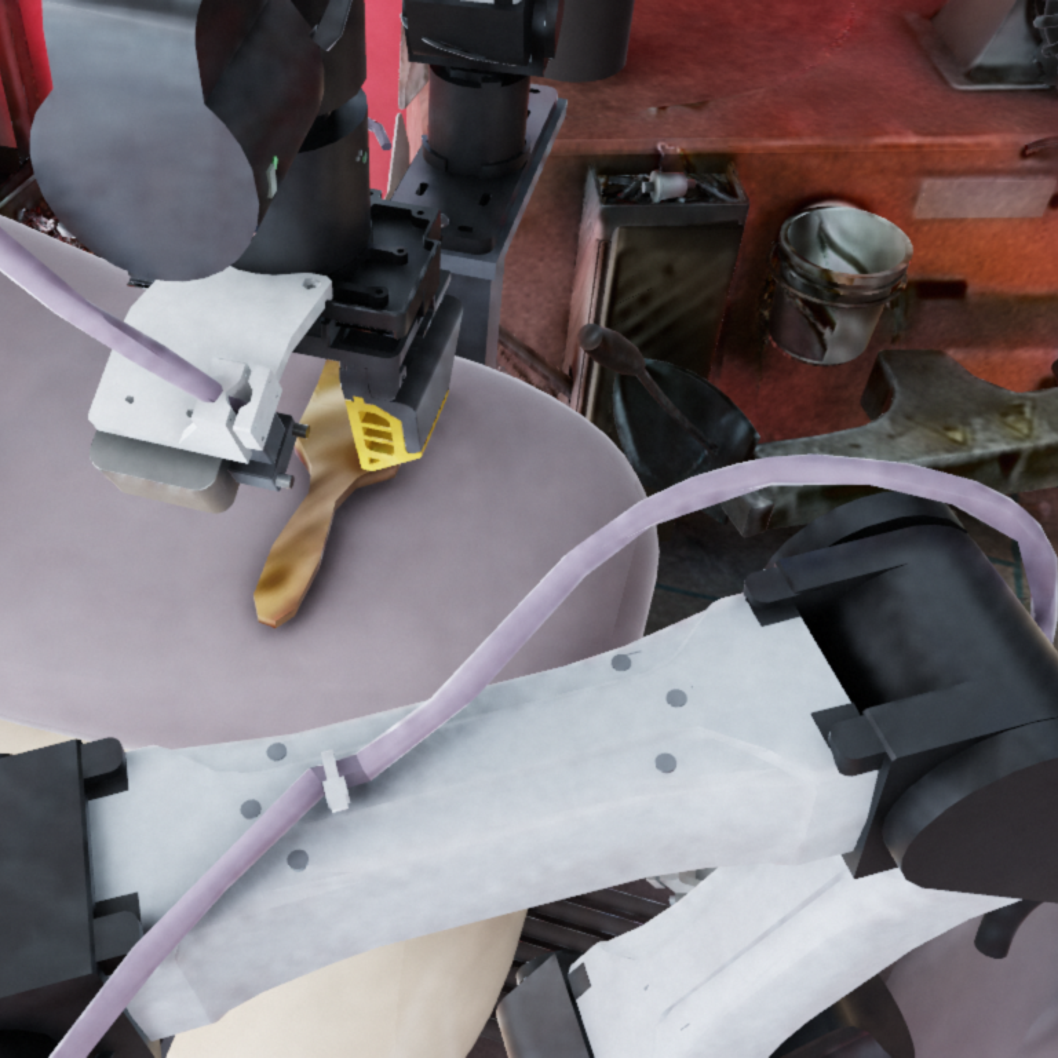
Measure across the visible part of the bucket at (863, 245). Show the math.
Real span ≈ 12.5 cm
Opposite edges: (778, 254), (913, 254)
Span in the image = 913 − 778 = 135 px
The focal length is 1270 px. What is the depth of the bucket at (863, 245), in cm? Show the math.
Distance = focal length × real span ÷ span in the image = 1270 × 12.5 ÷ 135 = 117.6 cm
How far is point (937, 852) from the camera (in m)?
0.32
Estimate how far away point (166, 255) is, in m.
0.31
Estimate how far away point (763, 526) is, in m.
1.25
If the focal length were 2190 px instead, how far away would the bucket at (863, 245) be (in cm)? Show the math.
Distance = focal length × real span ÷ span in the image = 2190 × 12.5 ÷ 135 = 202.8 cm
